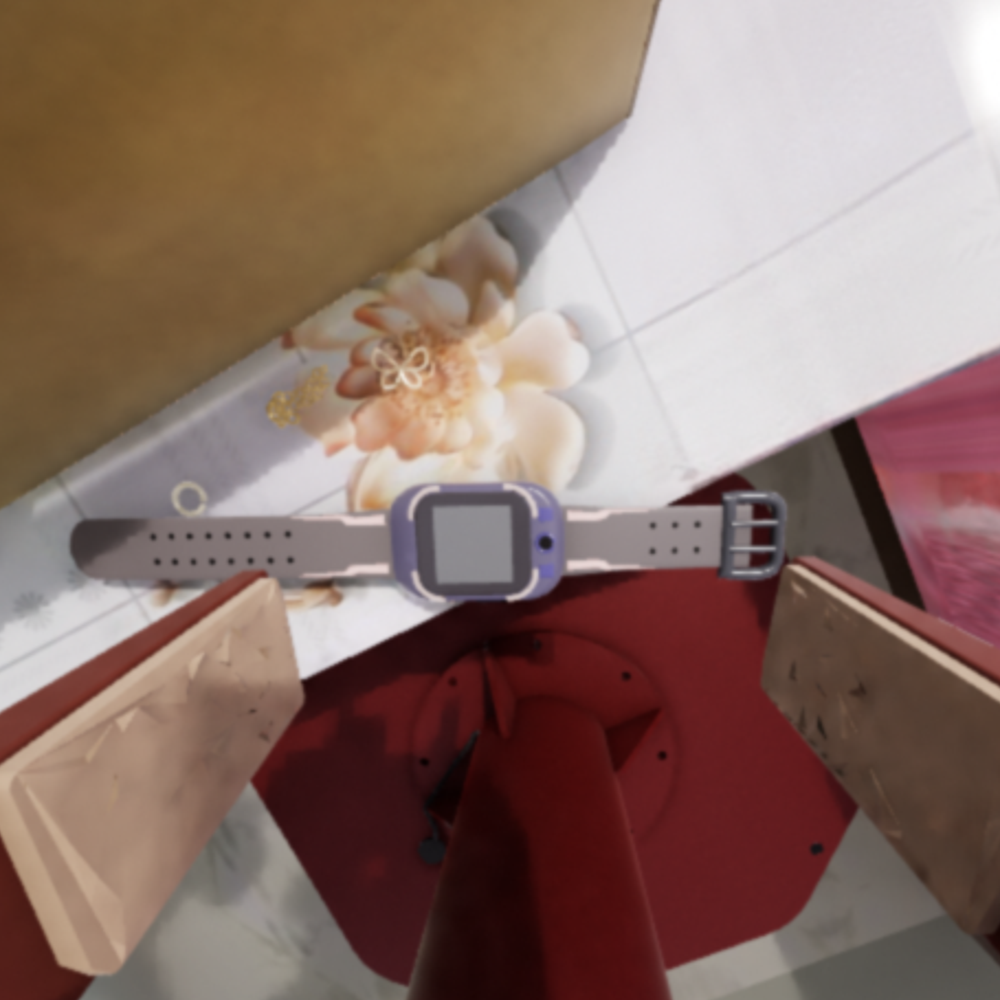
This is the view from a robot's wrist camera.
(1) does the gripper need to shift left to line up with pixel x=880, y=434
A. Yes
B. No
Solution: B. No
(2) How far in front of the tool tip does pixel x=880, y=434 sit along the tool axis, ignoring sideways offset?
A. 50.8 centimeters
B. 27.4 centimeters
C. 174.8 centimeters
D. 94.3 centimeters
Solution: B. 27.4 centimeters
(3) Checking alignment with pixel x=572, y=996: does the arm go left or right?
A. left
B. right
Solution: B. right
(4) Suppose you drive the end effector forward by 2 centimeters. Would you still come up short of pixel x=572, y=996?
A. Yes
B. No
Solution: A. Yes
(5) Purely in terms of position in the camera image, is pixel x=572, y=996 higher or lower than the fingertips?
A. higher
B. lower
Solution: B. lower
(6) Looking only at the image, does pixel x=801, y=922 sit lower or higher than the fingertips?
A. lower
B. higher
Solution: A. lower
